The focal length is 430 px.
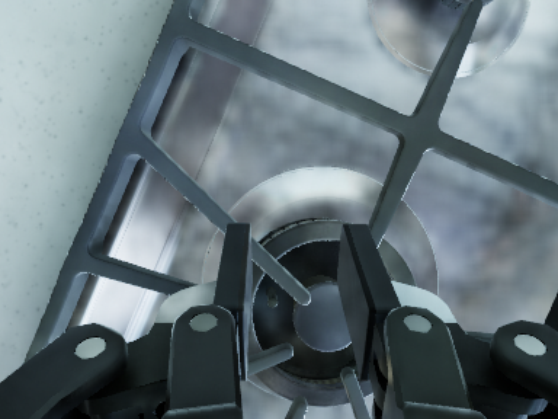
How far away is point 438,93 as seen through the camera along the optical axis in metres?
0.228

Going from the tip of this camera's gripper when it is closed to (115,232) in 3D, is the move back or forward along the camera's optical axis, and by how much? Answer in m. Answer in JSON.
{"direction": "forward", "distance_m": 0.125}

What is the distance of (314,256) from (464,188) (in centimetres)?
12.0

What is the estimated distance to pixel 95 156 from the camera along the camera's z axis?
0.263 meters

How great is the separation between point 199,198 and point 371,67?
0.161 meters

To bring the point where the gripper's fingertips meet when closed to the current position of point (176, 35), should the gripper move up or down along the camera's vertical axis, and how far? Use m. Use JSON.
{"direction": "up", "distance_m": 0.100}

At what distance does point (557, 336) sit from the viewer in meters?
0.079

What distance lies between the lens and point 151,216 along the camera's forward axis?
0.271 m

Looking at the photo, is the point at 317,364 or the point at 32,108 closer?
the point at 32,108

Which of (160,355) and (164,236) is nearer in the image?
(160,355)

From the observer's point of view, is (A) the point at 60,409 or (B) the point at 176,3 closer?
(A) the point at 60,409

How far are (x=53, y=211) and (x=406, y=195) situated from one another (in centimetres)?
23.4

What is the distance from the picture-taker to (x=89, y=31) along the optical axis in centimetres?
25.8

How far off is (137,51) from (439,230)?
0.771ft

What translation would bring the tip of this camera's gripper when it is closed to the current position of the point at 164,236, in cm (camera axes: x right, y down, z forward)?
(-8.2, 0.6, 16.1)

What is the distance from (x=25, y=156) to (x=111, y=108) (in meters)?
0.059

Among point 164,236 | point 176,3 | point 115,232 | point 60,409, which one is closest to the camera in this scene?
point 60,409

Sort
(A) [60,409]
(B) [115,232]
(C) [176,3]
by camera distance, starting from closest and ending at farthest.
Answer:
1. (A) [60,409]
2. (C) [176,3]
3. (B) [115,232]

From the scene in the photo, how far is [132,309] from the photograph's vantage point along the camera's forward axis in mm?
290

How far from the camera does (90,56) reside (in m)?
0.259

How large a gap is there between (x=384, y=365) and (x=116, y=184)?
0.591ft

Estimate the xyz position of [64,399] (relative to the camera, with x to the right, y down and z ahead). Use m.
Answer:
(-0.034, 0.030, 0.067)

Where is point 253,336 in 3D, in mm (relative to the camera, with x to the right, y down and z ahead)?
(-16, 78, 264)

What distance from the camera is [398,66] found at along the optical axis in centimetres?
30.3

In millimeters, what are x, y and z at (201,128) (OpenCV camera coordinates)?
(-50, -52, 279)

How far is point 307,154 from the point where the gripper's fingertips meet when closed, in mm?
183

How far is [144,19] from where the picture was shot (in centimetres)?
26.0
